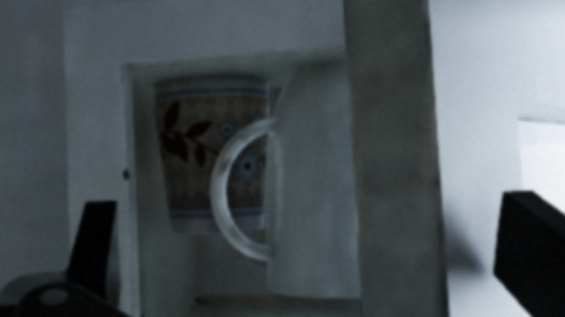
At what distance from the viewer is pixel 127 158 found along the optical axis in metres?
0.419

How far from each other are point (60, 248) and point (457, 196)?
66.1cm

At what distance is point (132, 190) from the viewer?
1.402 feet

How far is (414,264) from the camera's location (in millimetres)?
155

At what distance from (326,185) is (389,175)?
0.280m

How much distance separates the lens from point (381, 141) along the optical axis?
0.524 feet

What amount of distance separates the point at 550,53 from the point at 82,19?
0.290 metres

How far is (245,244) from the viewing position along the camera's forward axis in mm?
456

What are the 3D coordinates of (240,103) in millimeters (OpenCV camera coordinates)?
(-30, -39, 494)

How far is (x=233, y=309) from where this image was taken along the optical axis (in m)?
0.647

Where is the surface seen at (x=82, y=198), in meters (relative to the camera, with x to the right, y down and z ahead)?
(-0.123, 0.025, 0.419)

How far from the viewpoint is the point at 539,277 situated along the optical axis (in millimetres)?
151

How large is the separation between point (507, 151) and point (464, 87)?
0.097ft

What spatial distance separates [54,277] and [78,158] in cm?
30.9

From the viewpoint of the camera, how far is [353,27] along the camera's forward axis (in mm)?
163

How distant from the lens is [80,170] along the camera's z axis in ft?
1.375

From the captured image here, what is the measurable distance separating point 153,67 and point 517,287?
1.065ft

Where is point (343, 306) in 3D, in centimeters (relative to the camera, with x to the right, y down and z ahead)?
(5.4, 13.4, 65.5)
